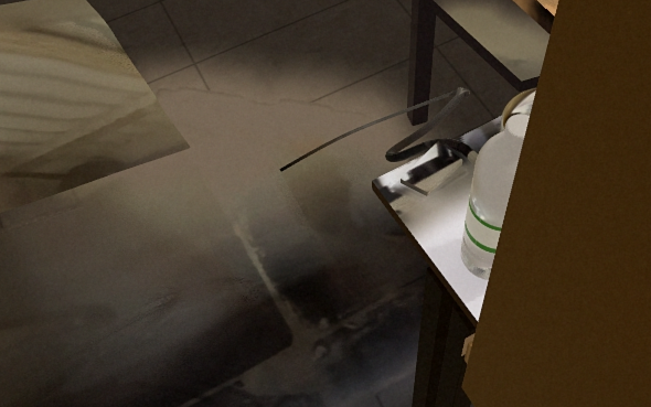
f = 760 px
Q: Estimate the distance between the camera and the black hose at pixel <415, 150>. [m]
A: 0.98m.
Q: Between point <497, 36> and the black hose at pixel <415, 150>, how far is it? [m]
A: 0.61m.
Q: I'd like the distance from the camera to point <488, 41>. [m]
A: 1.49m.
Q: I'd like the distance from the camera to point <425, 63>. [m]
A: 1.72m.
